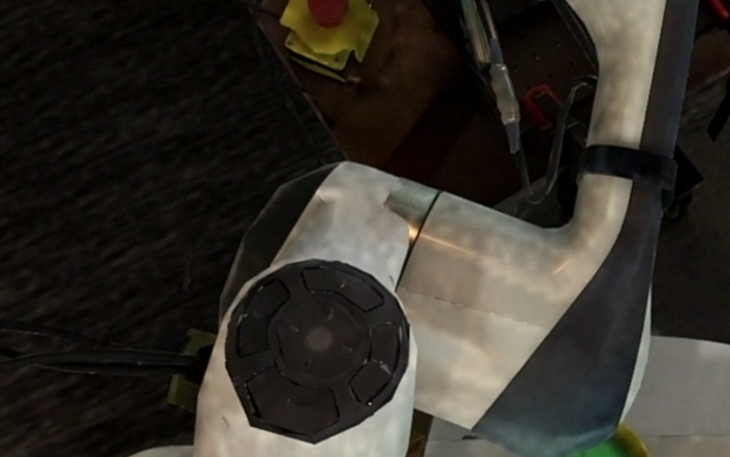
How far is the stop button at (336, 13) beyond the spot at (307, 201) as seen from the camera? Reply in plain English. Answer: Depth difference is 0.69 meters.
What distance separates the spot at (622, 131) from the camera? Reply in plain English. Answer: Close to 0.59 meters.
Give the depth of the spot at (632, 8) relative to the camera. Reply in plain English. Answer: 0.59 meters.
Now find how far the stop button at (336, 13) is from the spot at (622, 131). Reply in plain English. Answer: roughly 0.72 meters
What distance separates the spot at (307, 201) from the spot at (289, 6)? Reply in plain English. Answer: The distance is about 0.75 meters.
